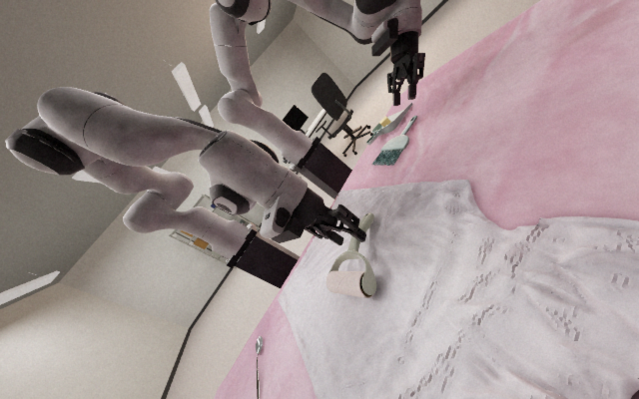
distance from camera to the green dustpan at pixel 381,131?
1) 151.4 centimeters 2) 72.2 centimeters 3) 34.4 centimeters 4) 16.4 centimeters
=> 2) 72.2 centimeters
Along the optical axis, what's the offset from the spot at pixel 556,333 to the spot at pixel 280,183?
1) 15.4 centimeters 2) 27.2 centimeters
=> 1) 15.4 centimeters
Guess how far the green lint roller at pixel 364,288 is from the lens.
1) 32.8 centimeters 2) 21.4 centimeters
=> 1) 32.8 centimeters
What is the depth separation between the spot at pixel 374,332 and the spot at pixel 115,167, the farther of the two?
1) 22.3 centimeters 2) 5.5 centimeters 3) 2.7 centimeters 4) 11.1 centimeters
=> 1) 22.3 centimeters
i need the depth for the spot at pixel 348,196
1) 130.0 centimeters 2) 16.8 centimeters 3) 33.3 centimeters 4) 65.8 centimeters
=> 4) 65.8 centimeters
